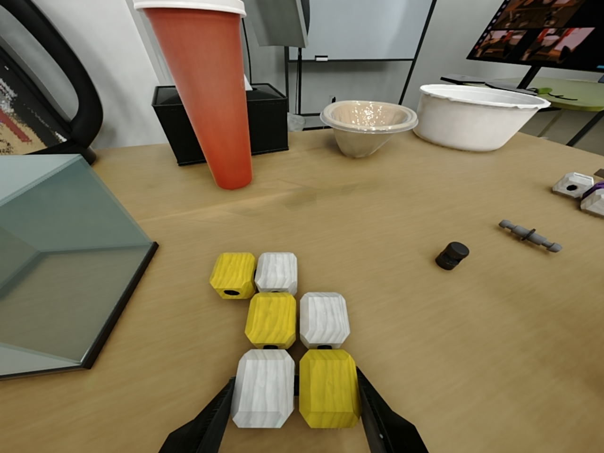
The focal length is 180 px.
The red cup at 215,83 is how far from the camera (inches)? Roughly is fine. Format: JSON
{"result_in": 7}
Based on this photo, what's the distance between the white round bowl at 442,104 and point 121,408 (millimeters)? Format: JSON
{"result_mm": 595}
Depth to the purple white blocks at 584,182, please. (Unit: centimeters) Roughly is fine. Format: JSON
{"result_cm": 26}
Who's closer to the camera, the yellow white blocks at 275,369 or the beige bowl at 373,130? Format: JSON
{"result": "yellow white blocks"}
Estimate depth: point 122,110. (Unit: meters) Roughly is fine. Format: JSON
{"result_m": 0.34}
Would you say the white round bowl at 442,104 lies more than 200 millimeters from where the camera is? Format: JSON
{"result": true}
